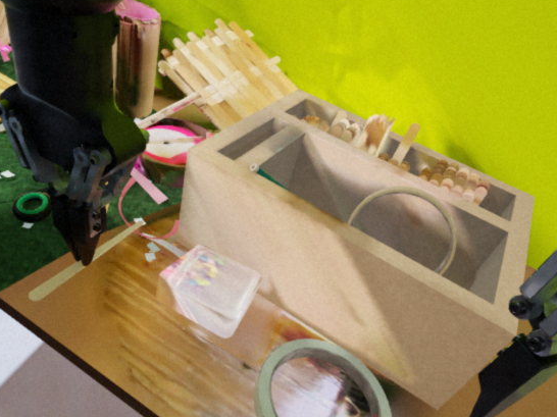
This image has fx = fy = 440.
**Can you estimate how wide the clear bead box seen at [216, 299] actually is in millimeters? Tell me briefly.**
Looks like 69 millimetres.

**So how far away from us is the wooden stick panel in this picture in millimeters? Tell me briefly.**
The wooden stick panel sits about 497 millimetres away.

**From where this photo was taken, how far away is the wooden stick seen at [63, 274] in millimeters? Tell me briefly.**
About 312 millimetres from the camera.

